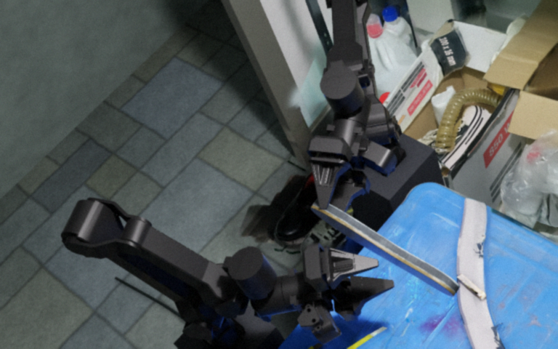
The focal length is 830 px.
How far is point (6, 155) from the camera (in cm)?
261.7
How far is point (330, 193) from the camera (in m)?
1.258
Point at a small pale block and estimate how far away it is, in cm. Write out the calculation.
Pixel: (463, 281)
Opposite edges: (458, 276), (484, 298)
Apparent size = sqrt((484 - 458)**2 + (298 - 276)**2) = 34 px
Actual size ~ 5.7 cm
Distance from the camera = focal length * actual size / apparent size = 830 * 5.7 / 34 = 139.1 cm
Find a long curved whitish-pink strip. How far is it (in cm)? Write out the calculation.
Pixel: (466, 259)
Opposite edges: (457, 245), (483, 246)
Apparent size = sqrt((483 - 457)**2 + (246 - 245)**2) = 26 px
Actual size ~ 4.4 cm
Distance from the camera = focal length * actual size / apparent size = 830 * 4.4 / 26 = 140.5 cm
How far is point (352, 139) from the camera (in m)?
1.309
